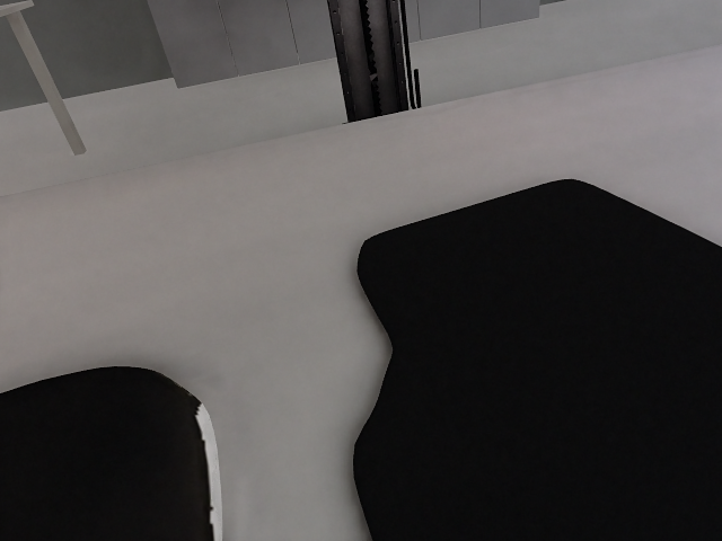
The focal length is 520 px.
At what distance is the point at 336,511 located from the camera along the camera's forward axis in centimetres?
11.7

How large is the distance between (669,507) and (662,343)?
0.157 ft

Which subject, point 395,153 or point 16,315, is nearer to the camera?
point 16,315

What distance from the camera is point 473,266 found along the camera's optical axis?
17.7cm

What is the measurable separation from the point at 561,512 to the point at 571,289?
2.92 inches

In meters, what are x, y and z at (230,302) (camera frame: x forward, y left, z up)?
(0.190, 0.048, -0.012)

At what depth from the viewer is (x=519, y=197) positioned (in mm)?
211

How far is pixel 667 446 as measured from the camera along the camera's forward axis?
0.113 meters

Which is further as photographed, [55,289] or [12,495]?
[55,289]

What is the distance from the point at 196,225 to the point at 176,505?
153 mm

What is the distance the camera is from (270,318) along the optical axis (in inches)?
7.03

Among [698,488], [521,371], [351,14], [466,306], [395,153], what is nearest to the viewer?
[698,488]

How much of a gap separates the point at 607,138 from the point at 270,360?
19.8cm

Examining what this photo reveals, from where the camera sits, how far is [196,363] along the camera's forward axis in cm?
16.5

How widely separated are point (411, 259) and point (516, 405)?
72 millimetres

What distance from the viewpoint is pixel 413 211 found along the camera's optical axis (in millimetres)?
225

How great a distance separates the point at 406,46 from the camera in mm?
1165

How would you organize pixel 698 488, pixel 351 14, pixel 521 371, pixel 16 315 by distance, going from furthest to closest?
pixel 351 14 > pixel 16 315 > pixel 521 371 > pixel 698 488

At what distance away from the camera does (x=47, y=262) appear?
0.782 ft

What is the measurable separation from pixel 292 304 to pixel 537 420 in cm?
9.2

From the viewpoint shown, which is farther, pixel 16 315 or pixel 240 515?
pixel 16 315

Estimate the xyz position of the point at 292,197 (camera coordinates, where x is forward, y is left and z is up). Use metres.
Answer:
(0.254, 0.033, 0.036)

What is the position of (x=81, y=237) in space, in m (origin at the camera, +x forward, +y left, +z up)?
(0.254, 0.136, 0.016)
